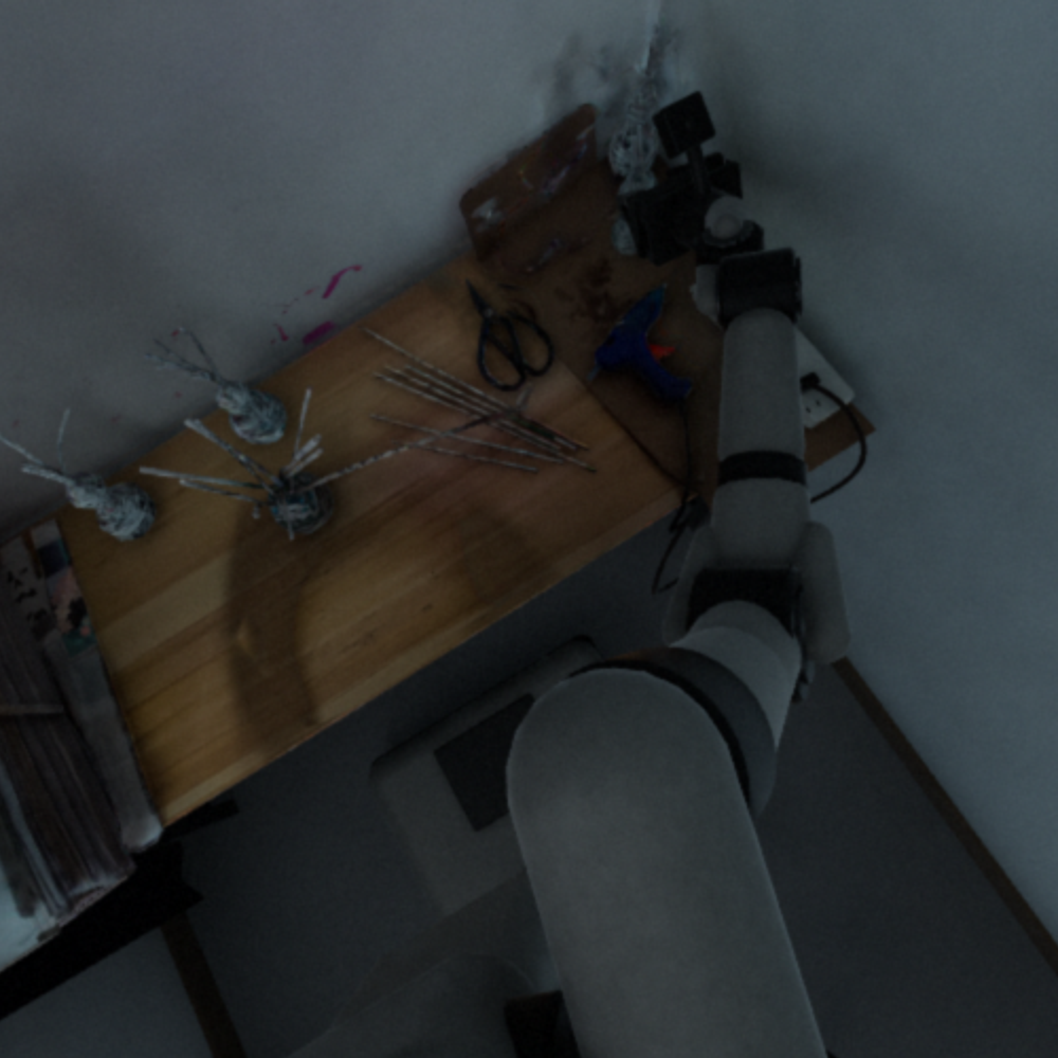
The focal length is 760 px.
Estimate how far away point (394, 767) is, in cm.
133.8
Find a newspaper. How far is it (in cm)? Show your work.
Position in the image: (60, 652)
Edges: (12, 541), (162, 824)
Size in pixels = √((162 − 12)² + (824 − 541)²) = 320 px
Physical size ≈ 38.6 cm
Depth = focal length × physical size / size in pixels = 760 × 38.6 / 320 = 91.7 cm
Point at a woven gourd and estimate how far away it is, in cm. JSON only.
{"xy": [111, 506], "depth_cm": 85.8}
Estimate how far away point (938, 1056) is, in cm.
128.4
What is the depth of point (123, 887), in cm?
127.7
